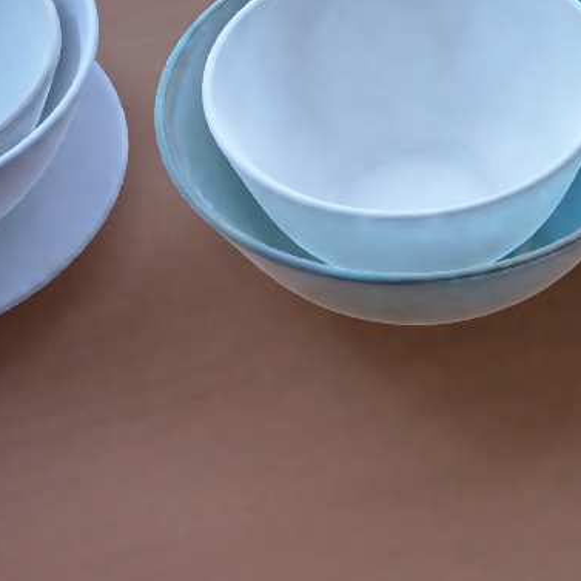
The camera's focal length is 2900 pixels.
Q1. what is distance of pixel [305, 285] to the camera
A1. Depth: 799 mm.

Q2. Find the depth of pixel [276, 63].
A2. I'd say 862 mm.

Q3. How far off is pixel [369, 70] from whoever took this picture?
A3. The depth is 879 mm.

